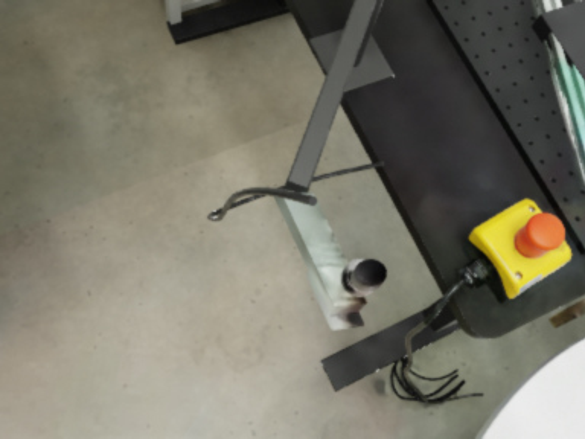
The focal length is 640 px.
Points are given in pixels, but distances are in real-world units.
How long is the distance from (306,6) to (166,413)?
94.9 cm

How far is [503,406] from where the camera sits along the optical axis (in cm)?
77.4

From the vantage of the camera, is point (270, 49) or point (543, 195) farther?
point (270, 49)

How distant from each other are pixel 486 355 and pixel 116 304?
2.866ft

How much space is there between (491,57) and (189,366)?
37.72 inches

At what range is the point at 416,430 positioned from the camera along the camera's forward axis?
1.43 metres

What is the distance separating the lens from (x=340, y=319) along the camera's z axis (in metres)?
0.43

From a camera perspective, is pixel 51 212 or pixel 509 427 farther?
pixel 51 212

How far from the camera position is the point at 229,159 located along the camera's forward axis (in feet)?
5.29

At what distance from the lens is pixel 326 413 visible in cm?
142.2

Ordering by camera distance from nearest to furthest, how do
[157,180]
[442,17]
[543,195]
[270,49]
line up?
[543,195] < [442,17] < [157,180] < [270,49]

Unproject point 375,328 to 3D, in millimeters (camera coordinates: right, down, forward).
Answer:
(197, 258, 1505)

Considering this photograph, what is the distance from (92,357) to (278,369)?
1.330ft

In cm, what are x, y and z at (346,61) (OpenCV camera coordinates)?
(3.9, -11.4, 46.3)

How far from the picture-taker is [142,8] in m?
1.74

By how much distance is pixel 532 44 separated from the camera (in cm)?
78.4

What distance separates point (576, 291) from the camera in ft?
2.24
